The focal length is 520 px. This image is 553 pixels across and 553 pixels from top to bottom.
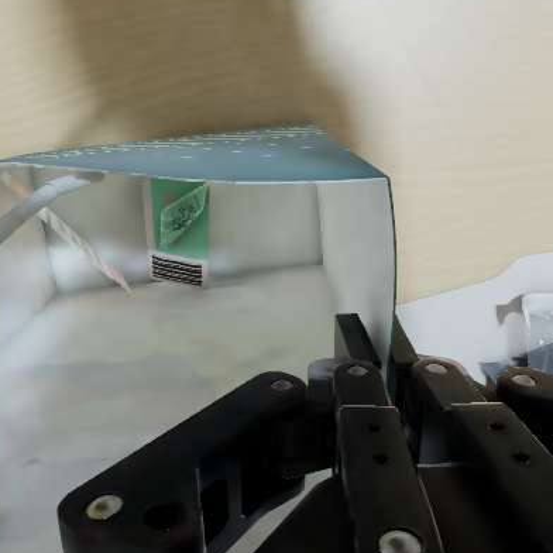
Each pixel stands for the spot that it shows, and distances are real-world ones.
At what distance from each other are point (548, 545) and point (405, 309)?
1.165 ft

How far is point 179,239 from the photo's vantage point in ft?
1.16

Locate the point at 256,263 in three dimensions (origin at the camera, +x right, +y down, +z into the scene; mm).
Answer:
(-16, -10, 405)

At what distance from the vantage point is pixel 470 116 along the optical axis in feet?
1.24

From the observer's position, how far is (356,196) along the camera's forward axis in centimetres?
18.6

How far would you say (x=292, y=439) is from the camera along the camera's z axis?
11.9 cm

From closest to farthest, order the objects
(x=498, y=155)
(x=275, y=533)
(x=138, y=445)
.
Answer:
1. (x=275, y=533)
2. (x=138, y=445)
3. (x=498, y=155)

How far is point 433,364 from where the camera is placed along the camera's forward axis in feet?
0.41

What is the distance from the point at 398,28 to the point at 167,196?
196mm

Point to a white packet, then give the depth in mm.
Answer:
(76, 244), 338 mm

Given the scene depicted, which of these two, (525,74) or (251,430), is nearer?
(251,430)

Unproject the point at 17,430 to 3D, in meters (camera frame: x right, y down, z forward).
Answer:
(-0.114, 0.068, 0.232)

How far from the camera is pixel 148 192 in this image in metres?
0.34

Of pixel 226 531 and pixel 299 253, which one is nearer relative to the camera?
pixel 226 531

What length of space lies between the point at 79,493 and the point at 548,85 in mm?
402

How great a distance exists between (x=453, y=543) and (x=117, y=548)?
5.0 centimetres

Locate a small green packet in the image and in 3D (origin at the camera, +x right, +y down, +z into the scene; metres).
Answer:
(185, 212), at (-0.053, -0.038, 0.309)

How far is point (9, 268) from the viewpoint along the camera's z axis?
0.34m

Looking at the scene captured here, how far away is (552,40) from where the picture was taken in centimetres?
36.2
